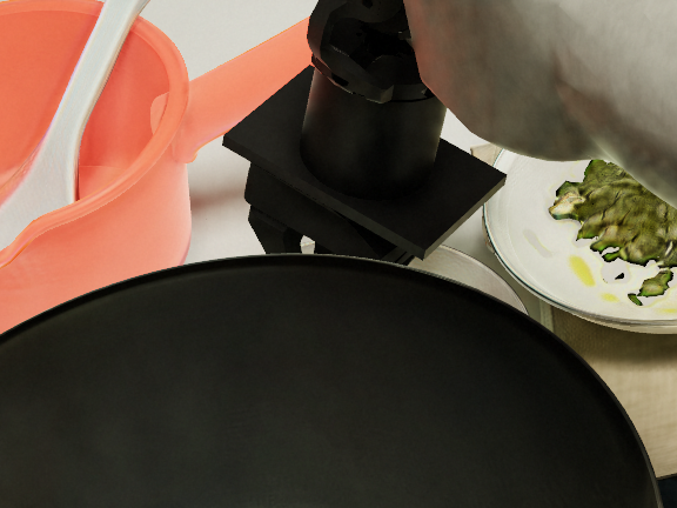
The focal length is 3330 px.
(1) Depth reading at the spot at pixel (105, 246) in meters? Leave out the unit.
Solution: 1.53
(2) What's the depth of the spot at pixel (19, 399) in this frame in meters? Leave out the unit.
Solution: 1.35
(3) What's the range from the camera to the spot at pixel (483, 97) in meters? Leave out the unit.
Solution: 1.22
